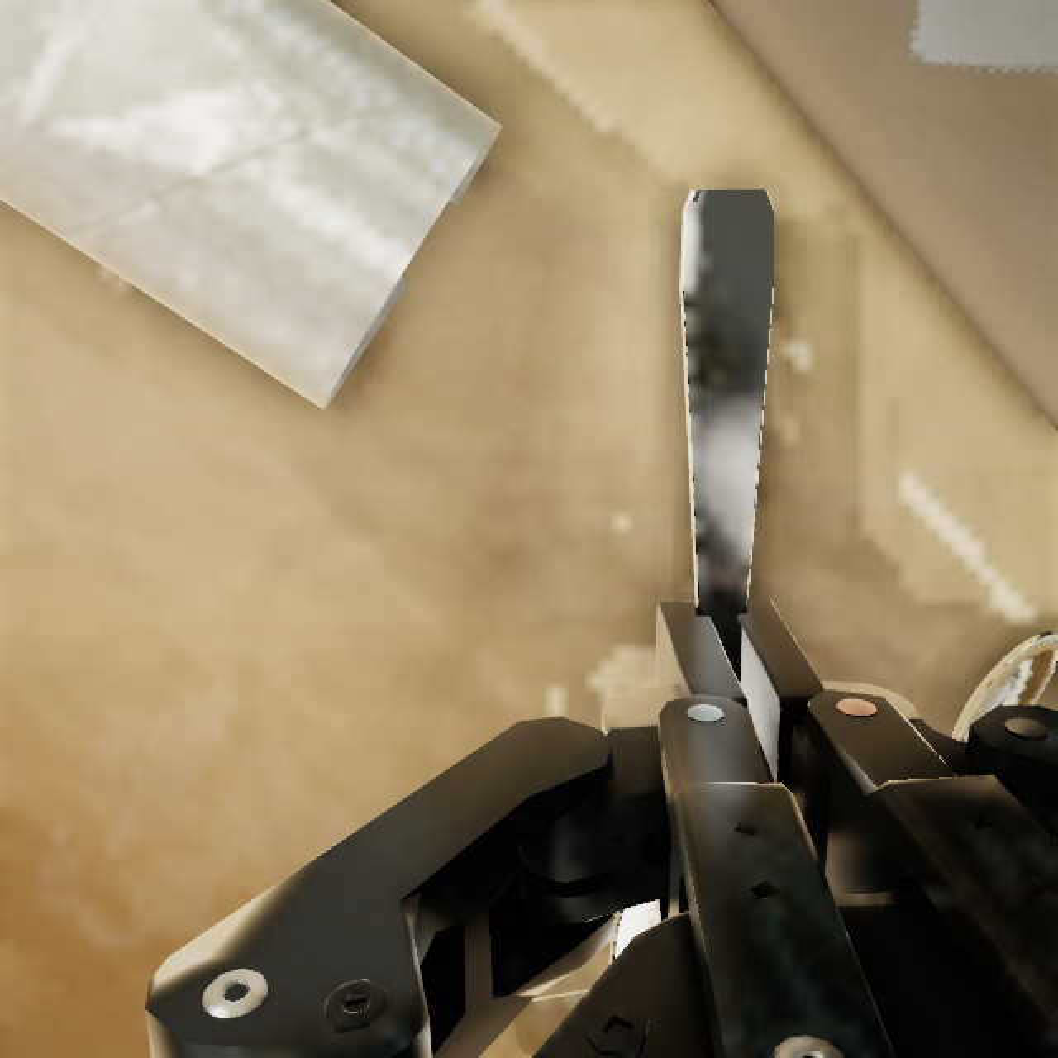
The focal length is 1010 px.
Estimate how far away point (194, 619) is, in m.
0.18
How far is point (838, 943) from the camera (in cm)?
8.0
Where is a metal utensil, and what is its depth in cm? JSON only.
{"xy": [734, 263], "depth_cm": 14.9}
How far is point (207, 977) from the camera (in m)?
0.08
